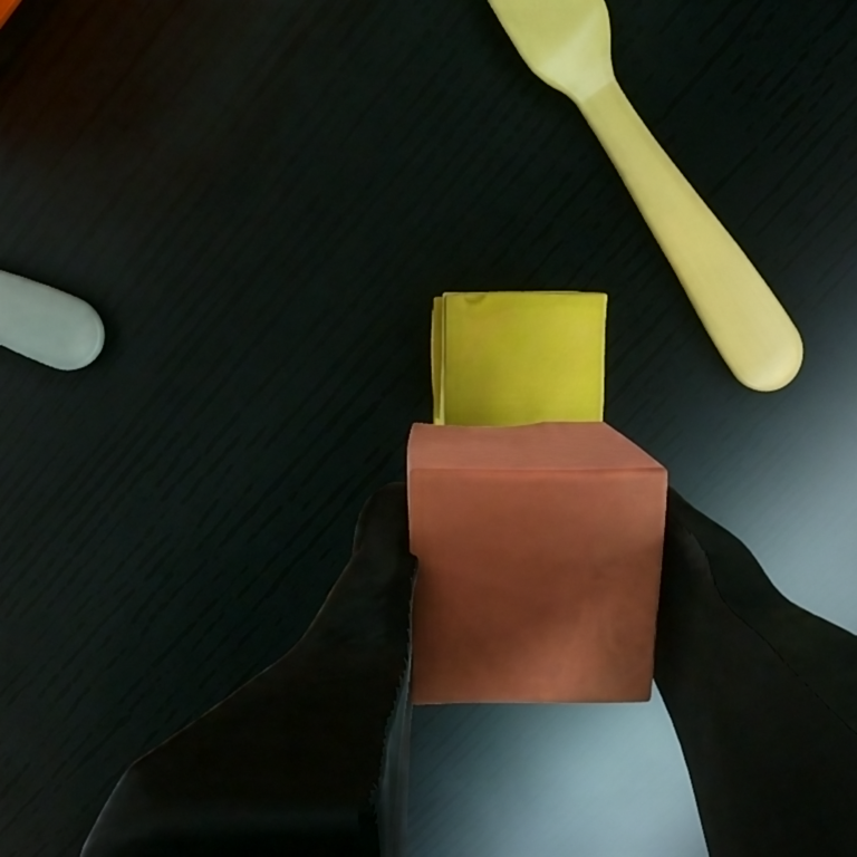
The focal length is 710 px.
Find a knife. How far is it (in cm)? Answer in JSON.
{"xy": [60, 329], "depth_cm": 20.7}
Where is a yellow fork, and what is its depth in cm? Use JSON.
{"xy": [558, 32], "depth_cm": 18.6}
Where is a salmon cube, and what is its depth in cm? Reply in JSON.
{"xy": [565, 581], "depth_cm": 9.7}
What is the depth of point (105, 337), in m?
0.214
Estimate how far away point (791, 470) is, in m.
0.225
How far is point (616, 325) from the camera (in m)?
0.215
